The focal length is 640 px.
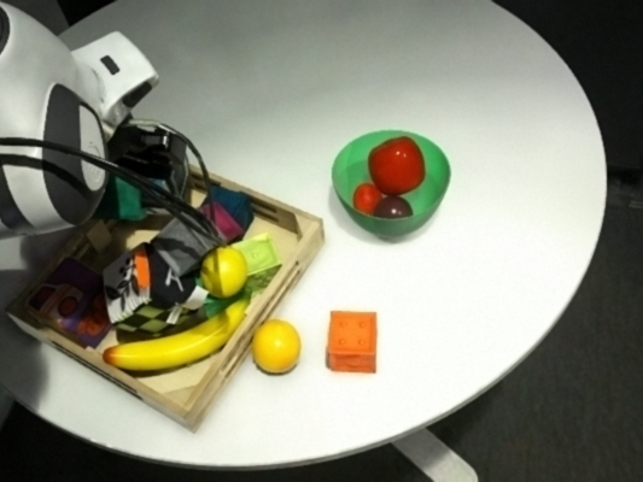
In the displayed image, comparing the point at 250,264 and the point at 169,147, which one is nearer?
the point at 169,147

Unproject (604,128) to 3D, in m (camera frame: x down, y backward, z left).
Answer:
(-0.278, -1.601, -0.700)

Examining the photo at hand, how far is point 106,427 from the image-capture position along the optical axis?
2.444 feet

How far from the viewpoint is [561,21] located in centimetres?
139.9

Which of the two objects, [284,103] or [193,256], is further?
[284,103]

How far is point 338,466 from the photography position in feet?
4.674

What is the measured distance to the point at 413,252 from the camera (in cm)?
85.4

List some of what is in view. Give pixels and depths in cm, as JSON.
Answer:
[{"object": "yellow banana", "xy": [191, 351], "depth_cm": 75.3}, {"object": "orange cube", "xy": [358, 329], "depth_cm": 73.8}, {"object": "yellow toy fruit", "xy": [281, 346], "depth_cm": 73.1}, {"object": "yellow lemon", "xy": [232, 269], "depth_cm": 73.6}, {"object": "red apple", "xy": [387, 162], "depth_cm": 82.6}]

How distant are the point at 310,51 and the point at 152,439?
27.33 inches

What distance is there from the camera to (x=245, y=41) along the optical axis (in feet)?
3.749

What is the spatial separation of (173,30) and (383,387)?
78.2 cm

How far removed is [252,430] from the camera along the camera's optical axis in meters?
0.730

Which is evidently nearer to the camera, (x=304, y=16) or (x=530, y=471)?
(x=304, y=16)

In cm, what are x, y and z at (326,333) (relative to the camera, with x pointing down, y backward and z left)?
(11.4, -79.4, -0.6)

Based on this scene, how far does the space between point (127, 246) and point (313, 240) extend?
0.871 feet

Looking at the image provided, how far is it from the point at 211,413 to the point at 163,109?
0.538 metres

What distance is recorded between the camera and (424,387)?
74.4 centimetres

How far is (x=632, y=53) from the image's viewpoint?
1.416 m
